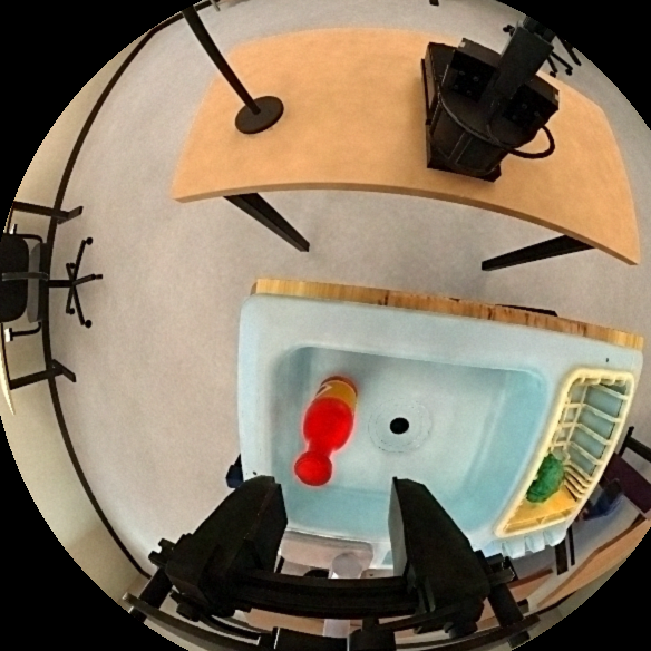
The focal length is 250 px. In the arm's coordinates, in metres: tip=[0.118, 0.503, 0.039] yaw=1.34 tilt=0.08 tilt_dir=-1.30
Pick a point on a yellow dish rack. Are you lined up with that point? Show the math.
Yellow dish rack: pixel (526, 513)
Where the gripper would land: (345, 428)
Offset right in the image ≈ 0.183 m
Offset up in the image ≈ -0.134 m
Image right, in the arm's axes = (cos(yaw), sin(yaw)) = (cos(1.34), sin(1.34)) = (0.229, 0.973)
Image up, in the arm's axes = (-sin(yaw), cos(yaw)) = (-0.973, 0.229)
Move = offset right × image right + offset up × image up = 0.183 × (0.229, 0.973) + (-0.134) × (-0.973, 0.229) = (0.172, 0.147) m
Target = tip + move = (0.118, 0.503) + (0.172, 0.147) = (0.290, 0.650) m
Length of the move = √(0.172² + 0.147²) = 0.226 m
Lined up (within 0.02 m)? 0.226 ≥ 0.02, so no
